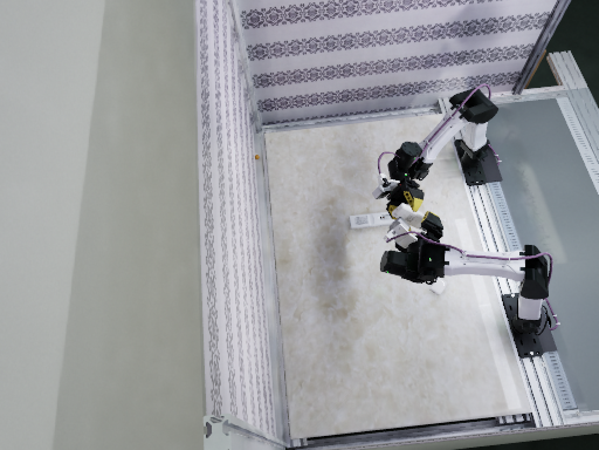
**Camera-wise, the surface at (399, 423) or the long white remote control at (386, 220), which is closer?**
The surface at (399, 423).

**farther from camera: the surface at (298, 168) or the surface at (233, 69)?**
The surface at (298, 168).

**Under 4 m from the camera, the surface at (476, 283)? (Y/N)**
Y.

**At what distance from the camera does the surface at (558, 1) appear?**
1.54 m.

**Depth of the surface at (401, 407) from the viewer?**
1.40 m.

**distance camera the surface at (201, 21)**
0.89 m.

**What's the distance between the surface at (298, 168) and the long white remote control at (386, 220)?**
0.39 m.

